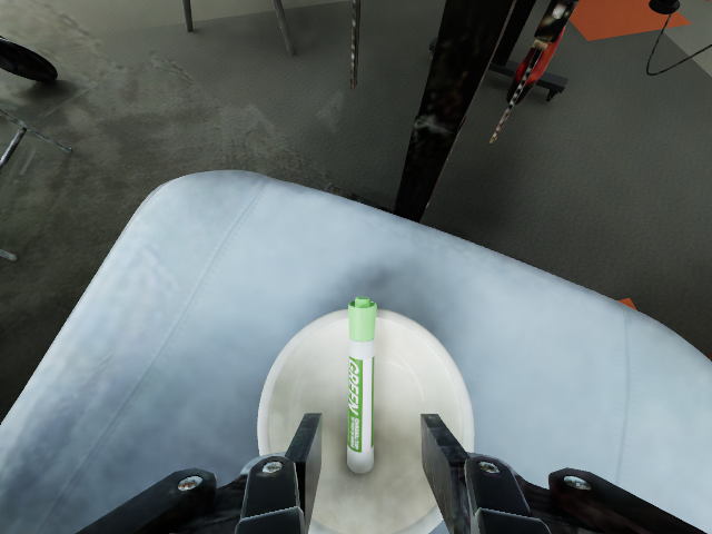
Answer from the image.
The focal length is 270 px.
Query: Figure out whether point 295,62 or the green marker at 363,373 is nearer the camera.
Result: green marker at 363,373
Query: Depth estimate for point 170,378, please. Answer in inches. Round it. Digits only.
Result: 9
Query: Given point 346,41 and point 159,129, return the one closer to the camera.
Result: point 159,129
